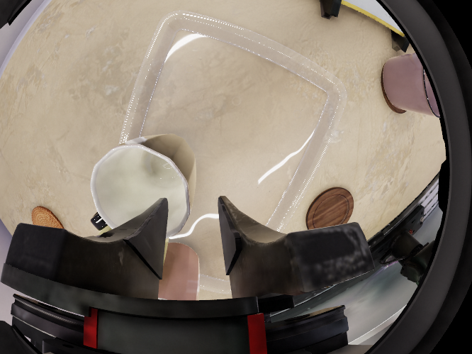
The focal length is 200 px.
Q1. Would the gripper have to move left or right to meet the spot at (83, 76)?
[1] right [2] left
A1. 2

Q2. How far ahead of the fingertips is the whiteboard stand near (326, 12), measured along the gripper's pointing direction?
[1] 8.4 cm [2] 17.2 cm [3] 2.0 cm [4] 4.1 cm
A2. 2

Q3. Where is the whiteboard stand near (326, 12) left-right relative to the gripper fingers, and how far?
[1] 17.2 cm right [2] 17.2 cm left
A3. 1

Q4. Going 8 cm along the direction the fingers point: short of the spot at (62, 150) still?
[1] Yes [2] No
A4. 1

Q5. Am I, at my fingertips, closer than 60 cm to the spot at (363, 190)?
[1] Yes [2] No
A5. 1

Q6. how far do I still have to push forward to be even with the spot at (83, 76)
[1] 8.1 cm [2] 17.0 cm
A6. 2

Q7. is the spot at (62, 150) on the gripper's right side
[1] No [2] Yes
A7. 1

